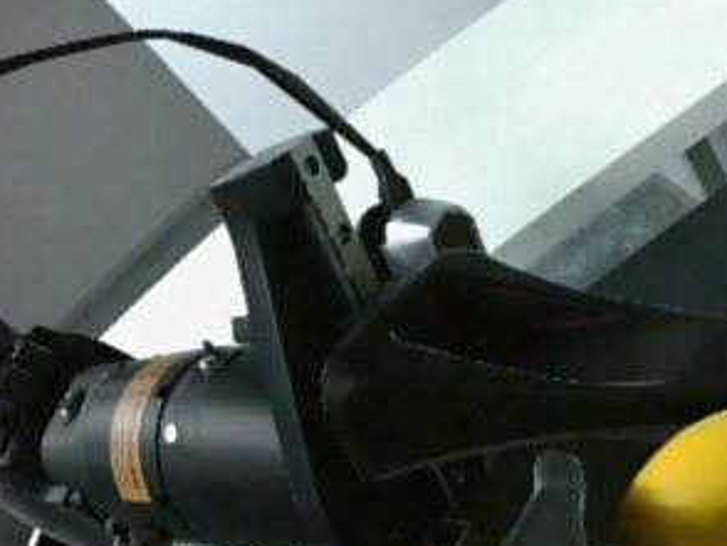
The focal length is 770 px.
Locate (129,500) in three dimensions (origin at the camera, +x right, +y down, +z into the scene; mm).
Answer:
(-66, 60, 201)

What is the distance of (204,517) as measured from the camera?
0.181 m

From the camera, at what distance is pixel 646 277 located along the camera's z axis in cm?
55.6

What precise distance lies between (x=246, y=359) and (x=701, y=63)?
23.10 inches

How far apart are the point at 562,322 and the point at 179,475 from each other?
0.100 metres

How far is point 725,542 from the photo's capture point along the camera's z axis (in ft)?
0.311

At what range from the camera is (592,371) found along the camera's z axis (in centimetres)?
12.9

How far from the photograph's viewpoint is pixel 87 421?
0.215 meters

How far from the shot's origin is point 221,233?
46.67 inches

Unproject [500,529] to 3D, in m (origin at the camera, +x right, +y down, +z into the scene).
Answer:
(0.028, 0.053, 0.150)

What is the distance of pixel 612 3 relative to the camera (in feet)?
2.795

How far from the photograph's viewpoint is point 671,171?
67.62 inches

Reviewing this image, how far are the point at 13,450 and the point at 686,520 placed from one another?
21.8cm

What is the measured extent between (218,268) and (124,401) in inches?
34.62

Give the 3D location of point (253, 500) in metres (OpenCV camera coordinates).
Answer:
(-0.025, 0.050, 0.165)

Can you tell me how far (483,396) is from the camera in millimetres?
126
